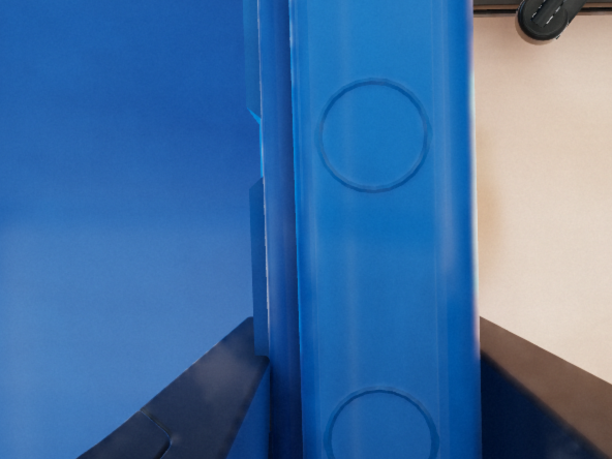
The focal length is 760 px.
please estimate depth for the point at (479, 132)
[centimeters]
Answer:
34.7 centimeters
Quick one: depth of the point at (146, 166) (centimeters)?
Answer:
28.3 centimeters
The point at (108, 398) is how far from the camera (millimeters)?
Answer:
290 millimeters
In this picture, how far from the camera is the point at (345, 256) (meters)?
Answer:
0.076 meters
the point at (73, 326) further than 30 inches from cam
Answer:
No
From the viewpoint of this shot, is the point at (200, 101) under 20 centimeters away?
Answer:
No
